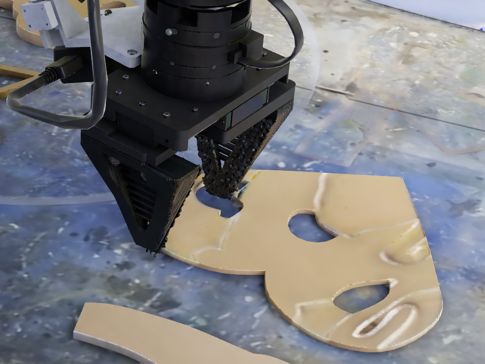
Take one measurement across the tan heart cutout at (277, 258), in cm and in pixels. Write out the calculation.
Physical span ≈ 15.8 cm
Edge pixels: (162, 252), (434, 267)
Span in pixels = sqrt((434 - 162)^2 + (267 - 252)^2) = 272 px
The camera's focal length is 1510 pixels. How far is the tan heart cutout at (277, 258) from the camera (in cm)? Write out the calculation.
Depth = focal length * physical span / span in pixels = 1510 * 15.8 / 272 = 87.7 cm
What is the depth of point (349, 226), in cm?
90.5
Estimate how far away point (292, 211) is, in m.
0.91
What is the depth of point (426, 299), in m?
0.86
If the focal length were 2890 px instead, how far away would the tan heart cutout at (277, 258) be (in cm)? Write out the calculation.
Depth = focal length * physical span / span in pixels = 2890 * 15.8 / 272 = 167.9 cm
